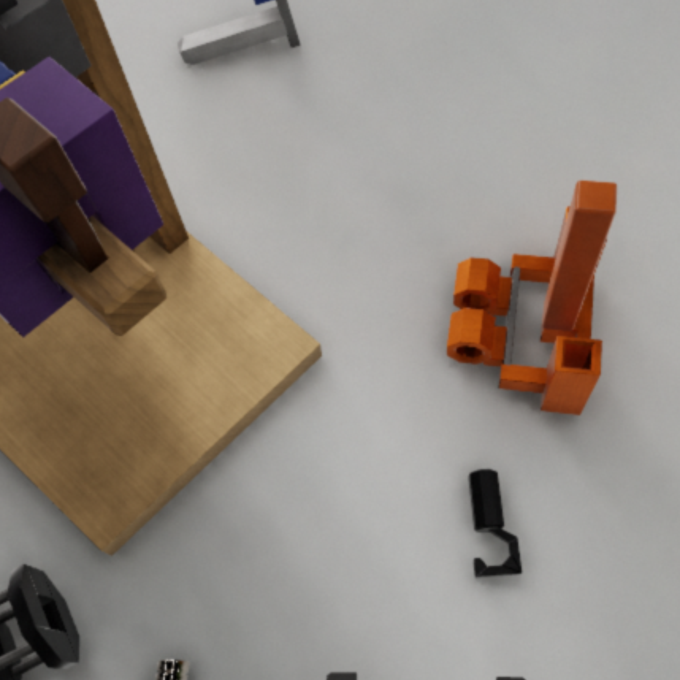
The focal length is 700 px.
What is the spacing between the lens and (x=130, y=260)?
19.4 cm

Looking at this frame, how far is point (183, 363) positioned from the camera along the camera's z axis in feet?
1.026

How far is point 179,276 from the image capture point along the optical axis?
13.12 inches

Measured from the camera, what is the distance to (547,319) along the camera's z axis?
304mm

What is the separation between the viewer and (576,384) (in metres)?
0.280

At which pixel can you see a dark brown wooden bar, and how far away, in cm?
(5, 135), 15.6 cm

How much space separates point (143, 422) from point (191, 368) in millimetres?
31

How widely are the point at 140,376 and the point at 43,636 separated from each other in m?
0.112

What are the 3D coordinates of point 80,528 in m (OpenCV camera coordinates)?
(-0.102, 0.077, 0.280)

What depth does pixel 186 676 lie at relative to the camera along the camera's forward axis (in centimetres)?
25.7

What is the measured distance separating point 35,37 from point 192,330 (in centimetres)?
12.7

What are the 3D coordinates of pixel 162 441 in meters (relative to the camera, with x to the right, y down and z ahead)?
(-0.072, 0.045, 0.296)

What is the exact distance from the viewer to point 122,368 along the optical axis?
1.026 feet

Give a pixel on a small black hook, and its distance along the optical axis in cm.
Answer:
(482, 490), 28.1 cm

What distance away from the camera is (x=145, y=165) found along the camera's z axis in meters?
0.294

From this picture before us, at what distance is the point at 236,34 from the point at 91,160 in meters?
0.239

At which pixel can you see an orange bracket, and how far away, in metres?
(481,281), 0.318 metres
